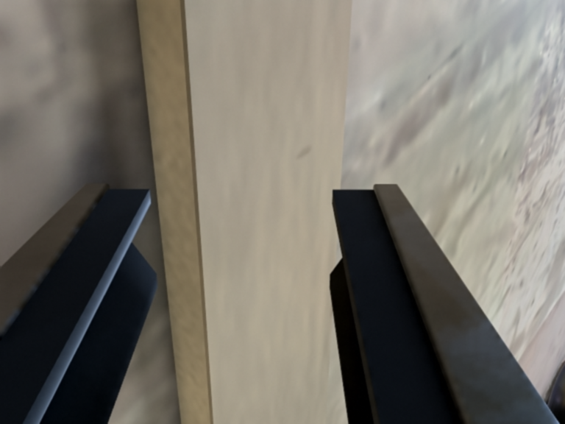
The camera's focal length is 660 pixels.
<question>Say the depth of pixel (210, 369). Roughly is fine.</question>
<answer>From the lens, pixel (210, 369) is about 17 cm away.</answer>
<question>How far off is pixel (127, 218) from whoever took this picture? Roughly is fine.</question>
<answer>In camera coordinates, pixel (127, 218) has a depth of 11 cm.</answer>
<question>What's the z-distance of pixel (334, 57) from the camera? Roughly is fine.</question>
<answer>Pixel (334, 57) sits 17 cm from the camera.</answer>
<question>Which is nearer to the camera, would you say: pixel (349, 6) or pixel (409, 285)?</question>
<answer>Of the two, pixel (349, 6) and pixel (409, 285), the one nearest the camera is pixel (409, 285).</answer>
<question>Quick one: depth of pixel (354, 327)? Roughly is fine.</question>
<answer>Seen from the camera, pixel (354, 327) lies at a depth of 10 cm.</answer>
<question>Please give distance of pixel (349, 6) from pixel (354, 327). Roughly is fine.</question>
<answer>The Euclidean distance from pixel (349, 6) to pixel (354, 327) measures 9 cm.</answer>
